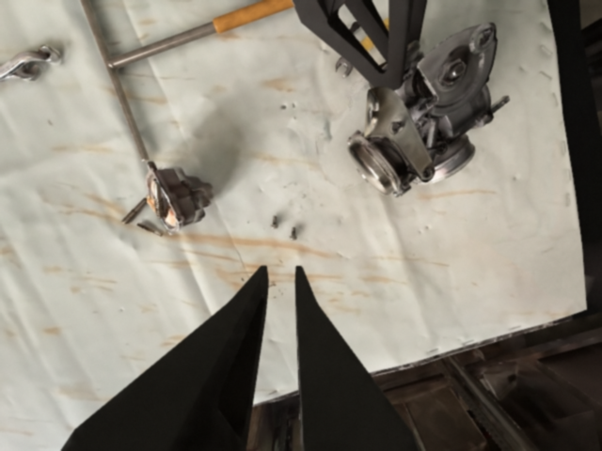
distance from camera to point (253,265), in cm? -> Roughly 23.5 cm
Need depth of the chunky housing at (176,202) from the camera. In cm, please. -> Roughly 18.1 cm
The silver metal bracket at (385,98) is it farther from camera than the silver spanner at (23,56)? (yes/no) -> No
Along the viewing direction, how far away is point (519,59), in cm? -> Roughly 19.6 cm
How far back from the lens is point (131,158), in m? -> Roughly 0.219 m
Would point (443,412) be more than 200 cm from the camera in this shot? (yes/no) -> No
